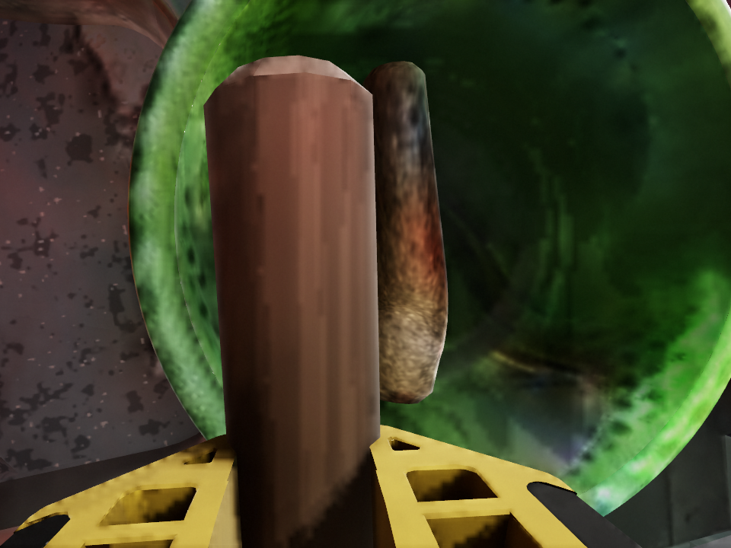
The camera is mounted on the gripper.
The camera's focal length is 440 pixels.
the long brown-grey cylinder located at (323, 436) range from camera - 7.0 centimetres
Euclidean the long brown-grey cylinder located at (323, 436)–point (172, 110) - 12.1 centimetres
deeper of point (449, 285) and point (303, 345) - point (449, 285)
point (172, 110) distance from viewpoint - 14.1 centimetres
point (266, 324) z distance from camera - 6.8 centimetres
